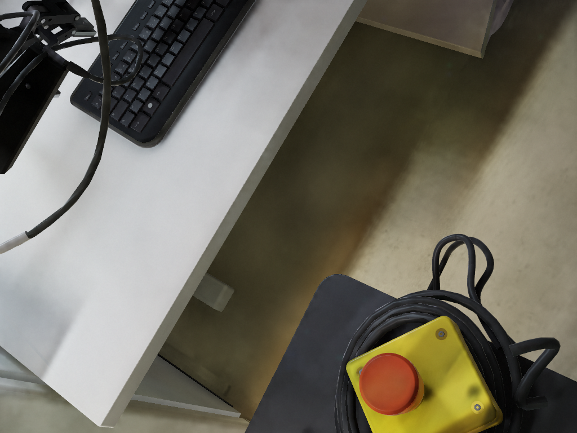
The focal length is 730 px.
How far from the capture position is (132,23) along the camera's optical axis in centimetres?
101.0

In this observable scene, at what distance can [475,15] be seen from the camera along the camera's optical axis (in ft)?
5.266

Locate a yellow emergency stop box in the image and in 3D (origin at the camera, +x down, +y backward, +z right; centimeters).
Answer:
(404, 378), at (10.2, -46.1, 7.4)

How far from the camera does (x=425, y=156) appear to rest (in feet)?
5.178

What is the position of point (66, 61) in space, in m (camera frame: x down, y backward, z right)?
(-0.142, -0.663, -0.203)

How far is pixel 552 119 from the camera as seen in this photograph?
150.0cm

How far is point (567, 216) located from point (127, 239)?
2.962 feet

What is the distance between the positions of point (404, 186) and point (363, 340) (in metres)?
1.040

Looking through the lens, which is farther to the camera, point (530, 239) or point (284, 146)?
point (284, 146)

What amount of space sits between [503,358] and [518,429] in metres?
0.054

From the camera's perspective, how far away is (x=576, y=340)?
1352mm

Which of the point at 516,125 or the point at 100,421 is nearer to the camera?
the point at 100,421

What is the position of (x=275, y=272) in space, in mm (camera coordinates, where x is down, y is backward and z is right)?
(124, -1626, -30)

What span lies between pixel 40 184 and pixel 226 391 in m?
0.735

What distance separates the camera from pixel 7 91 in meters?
0.614

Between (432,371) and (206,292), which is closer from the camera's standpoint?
(432,371)

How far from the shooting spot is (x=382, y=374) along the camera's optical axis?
0.466m

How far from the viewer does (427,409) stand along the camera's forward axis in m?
0.496
